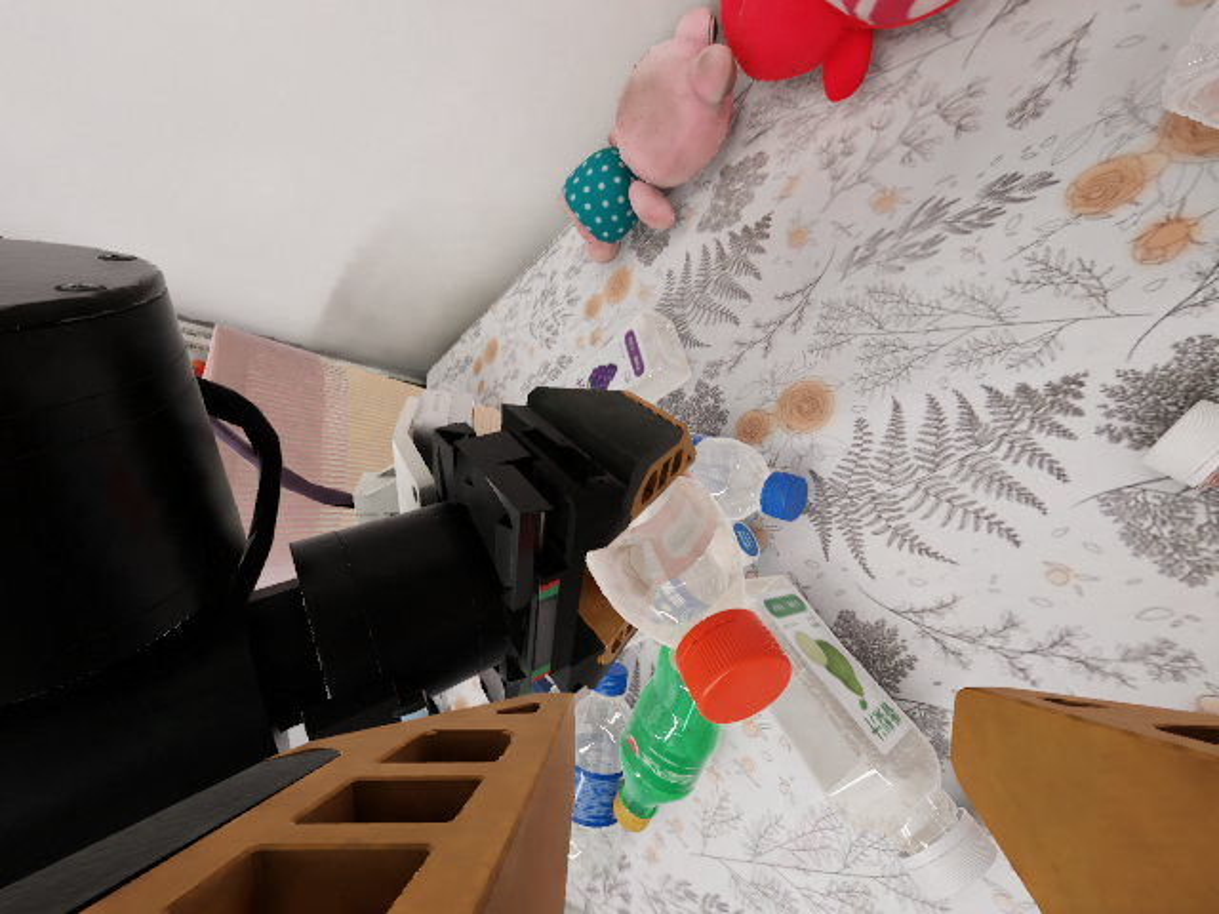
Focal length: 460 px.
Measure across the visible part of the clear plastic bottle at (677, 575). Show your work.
Actual span: about 5.0 cm
Opposite edges: (620, 614), (736, 537)
Apparent span = sqrt((736 - 620)^2 + (614 - 537)^2) = 139 px
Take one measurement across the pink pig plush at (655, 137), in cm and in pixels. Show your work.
Actual span: about 9.0 cm
Opposite edges: (615, 112), (704, 168)
Apparent span = sqrt((704 - 615)^2 + (168 - 112)^2) = 105 px
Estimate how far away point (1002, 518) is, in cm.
24.1
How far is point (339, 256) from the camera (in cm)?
60.0
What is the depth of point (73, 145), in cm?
43.5
